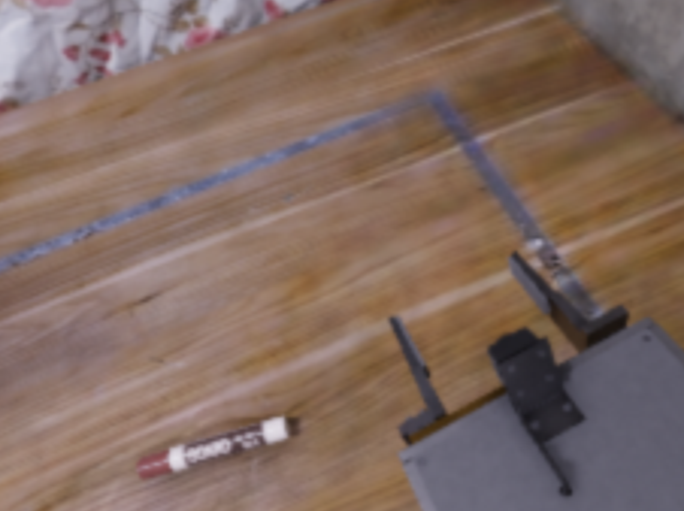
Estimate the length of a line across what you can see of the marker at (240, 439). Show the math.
True size: about 9.8 cm
Edge pixels: (169, 460), (287, 426)
Size in pixels = sqrt((287 - 169)^2 + (460 - 426)^2) = 123 px
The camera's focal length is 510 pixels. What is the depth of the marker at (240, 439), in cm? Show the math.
Distance = focal length * true size / size in pixels = 510 * 9.8 / 123 = 40.6 cm
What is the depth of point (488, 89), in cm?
62.0
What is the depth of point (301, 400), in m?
0.44
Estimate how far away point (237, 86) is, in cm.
66.8
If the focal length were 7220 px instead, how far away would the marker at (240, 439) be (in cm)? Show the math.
Distance = focal length * true size / size in pixels = 7220 * 9.8 / 123 = 575.3 cm
